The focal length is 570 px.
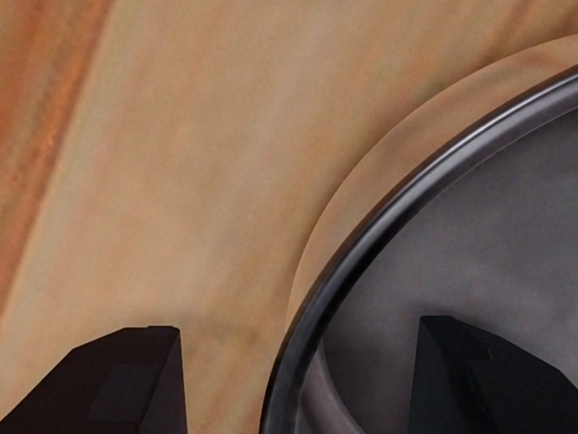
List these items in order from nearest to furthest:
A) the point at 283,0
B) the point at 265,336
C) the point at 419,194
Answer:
the point at 419,194 → the point at 283,0 → the point at 265,336

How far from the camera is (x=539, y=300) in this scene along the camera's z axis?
9.2 centimetres

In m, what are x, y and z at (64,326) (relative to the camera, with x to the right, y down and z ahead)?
(-0.036, 0.018, 0.092)

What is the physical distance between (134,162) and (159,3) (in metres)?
0.022

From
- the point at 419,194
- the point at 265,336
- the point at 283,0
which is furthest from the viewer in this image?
the point at 265,336

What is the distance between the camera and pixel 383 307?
0.299 ft

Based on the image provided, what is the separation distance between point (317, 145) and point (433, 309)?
0.109 feet

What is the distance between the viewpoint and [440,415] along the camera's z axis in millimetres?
66

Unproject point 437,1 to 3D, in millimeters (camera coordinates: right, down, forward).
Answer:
(19, -28, 73)

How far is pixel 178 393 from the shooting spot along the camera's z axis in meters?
0.075

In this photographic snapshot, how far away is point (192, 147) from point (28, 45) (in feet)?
0.082

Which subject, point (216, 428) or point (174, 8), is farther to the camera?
point (216, 428)

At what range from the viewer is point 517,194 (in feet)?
0.275

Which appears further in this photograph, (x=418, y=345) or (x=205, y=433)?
(x=205, y=433)

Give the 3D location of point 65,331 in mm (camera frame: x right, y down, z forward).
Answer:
(-37, 19, 93)

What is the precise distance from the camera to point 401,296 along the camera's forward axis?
0.297 ft

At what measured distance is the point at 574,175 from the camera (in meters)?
0.083

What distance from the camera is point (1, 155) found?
0.080 metres

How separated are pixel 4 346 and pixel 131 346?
3.7 centimetres

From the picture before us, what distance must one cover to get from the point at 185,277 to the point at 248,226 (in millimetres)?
13

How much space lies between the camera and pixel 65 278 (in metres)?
0.089

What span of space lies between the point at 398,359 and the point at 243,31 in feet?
0.189
